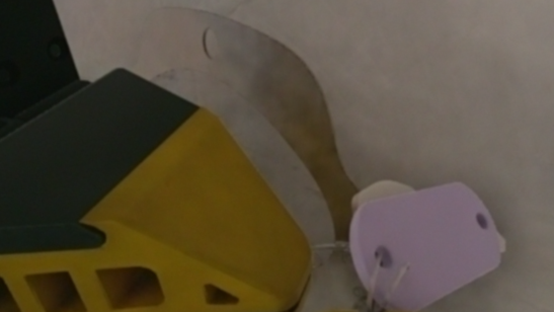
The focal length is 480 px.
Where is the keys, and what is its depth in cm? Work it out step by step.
Position in the image: (411, 232)
Edge pixels: (361, 190), (435, 299)
Apparent span = sqrt((435 - 361)^2 + (299 - 190)^2) = 132 px
Real span: about 2.5 cm
Depth = focal length * real span / apparent span = 480 * 2.5 / 132 = 9.1 cm
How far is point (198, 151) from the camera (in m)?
0.091
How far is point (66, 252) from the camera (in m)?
0.076
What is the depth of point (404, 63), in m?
0.178
